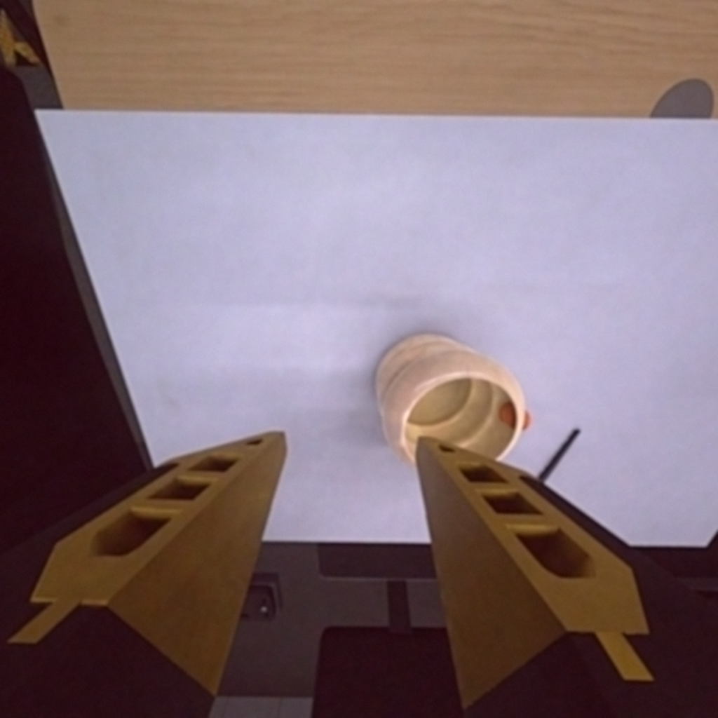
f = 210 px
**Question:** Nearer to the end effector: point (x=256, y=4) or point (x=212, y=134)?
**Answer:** Closest is point (x=212, y=134).

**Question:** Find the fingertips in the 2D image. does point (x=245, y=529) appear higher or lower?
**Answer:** In the 2D image, point (x=245, y=529) appears lower than the fingertips.

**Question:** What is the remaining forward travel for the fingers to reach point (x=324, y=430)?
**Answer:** 128 mm from the fingertips.

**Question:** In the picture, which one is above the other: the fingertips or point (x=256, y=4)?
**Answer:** Point (x=256, y=4) appears above the fingertips in the picture.

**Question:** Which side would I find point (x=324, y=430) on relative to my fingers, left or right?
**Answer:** Looks like left.

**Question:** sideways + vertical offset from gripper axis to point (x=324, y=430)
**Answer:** Shift 41 mm to the left and 119 mm down.

